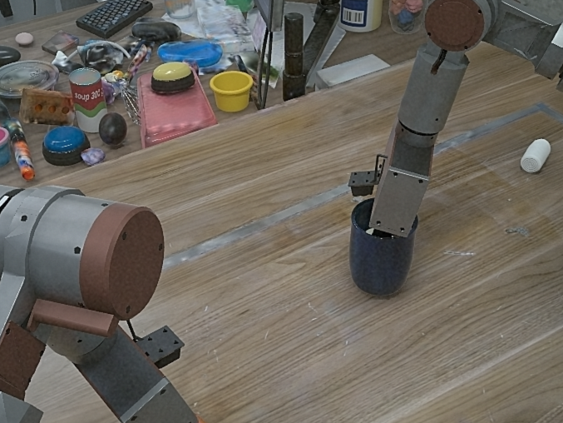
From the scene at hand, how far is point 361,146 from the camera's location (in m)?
1.212

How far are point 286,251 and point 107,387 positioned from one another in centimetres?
51.1

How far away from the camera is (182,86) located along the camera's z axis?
1405 mm

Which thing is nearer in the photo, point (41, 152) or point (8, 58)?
point (41, 152)

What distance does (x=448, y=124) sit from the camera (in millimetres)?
1259

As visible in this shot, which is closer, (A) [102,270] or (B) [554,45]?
(A) [102,270]

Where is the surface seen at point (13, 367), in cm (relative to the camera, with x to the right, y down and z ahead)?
(-14.7, 8.5, 40.0)

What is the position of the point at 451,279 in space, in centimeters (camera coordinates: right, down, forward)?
(22.2, 8.8, 97.5)

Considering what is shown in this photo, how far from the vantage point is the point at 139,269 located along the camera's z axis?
0.418m

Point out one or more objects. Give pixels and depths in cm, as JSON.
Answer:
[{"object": "brown rectangular block", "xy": [38, 113], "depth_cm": 136.1}, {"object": "keyboard", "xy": [98, 17], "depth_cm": 174.9}]

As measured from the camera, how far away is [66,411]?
0.816 meters

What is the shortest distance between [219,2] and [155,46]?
265 millimetres

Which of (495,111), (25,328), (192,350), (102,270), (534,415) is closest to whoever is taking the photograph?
(102,270)

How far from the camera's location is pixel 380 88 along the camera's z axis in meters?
1.353

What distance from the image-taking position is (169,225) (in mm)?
1062

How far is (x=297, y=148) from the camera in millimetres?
1208

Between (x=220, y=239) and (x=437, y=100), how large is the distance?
15.72 inches

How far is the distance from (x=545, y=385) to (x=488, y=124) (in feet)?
1.765
